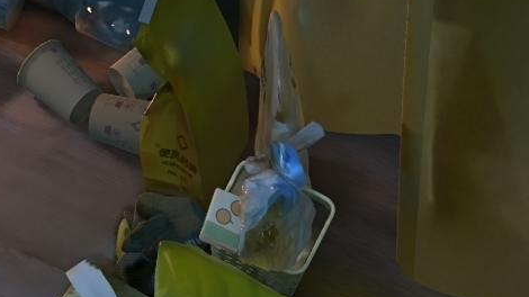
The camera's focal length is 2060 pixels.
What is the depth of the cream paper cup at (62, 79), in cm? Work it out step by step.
Actual size ≈ 6.1 cm
Opposite edges: (46, 103), (76, 61)
Size in pixels = √((76 − 46)² + (103 − 61)²) = 52 px
Depth = focal length × actual size ÷ size in pixels = 2060 × 6.1 ÷ 52 = 241.7 cm
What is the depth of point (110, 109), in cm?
241.3
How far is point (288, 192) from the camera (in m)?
2.20
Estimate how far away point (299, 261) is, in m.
2.23
